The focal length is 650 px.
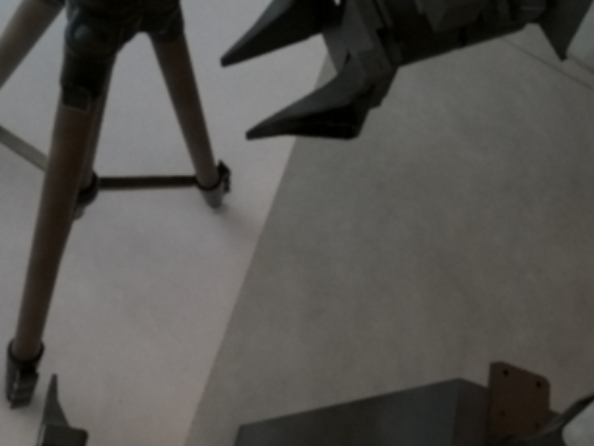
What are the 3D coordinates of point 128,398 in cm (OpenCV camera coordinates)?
(-14.7, 15.2, 59.7)

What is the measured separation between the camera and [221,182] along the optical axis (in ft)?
1.969

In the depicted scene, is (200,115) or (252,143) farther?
(252,143)

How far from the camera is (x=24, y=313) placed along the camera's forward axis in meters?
0.454

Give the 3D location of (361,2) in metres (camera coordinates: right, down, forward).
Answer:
(0.039, -0.133, 0.380)

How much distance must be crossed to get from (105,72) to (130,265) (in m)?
0.358

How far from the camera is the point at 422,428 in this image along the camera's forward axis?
67.4 centimetres

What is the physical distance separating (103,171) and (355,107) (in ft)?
1.046

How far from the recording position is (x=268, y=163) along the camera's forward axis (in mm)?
719

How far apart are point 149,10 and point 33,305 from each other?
9.16 inches

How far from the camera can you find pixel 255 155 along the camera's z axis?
28.23 inches

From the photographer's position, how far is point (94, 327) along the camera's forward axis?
0.606 metres

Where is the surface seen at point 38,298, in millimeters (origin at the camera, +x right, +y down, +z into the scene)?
(-167, 47, 437)

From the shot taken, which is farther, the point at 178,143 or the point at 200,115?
the point at 178,143

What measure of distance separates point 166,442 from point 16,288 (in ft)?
0.619

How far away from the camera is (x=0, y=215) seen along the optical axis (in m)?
0.608

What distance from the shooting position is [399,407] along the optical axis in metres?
0.736

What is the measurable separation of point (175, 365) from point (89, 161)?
0.792 feet

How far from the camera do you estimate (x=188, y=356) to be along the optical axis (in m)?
0.626

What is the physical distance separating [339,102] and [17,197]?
0.362 meters
